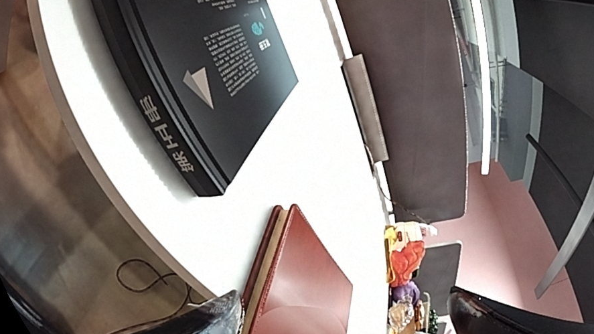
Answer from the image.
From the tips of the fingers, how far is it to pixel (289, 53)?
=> 31.3 centimeters away.
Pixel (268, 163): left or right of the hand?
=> Left, judging by the image.
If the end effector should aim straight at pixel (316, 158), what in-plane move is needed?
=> Move the gripper 2.5 centimeters left and 2.0 centimeters up.
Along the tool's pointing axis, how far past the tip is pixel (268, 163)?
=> About 16.2 centimeters.
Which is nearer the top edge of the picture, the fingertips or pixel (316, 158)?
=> Pixel (316, 158) is nearer the top of the picture than the fingertips.
